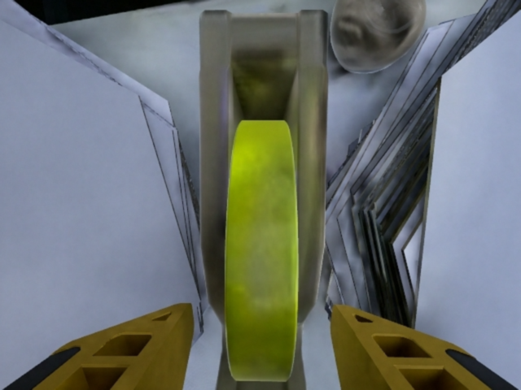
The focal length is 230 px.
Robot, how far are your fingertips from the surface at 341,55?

21.2 cm

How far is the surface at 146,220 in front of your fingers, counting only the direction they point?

7.7 cm

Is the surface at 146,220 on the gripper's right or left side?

left

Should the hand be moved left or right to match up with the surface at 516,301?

right

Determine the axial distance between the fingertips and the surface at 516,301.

0.9 cm

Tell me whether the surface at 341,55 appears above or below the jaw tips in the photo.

above

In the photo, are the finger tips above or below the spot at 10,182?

below

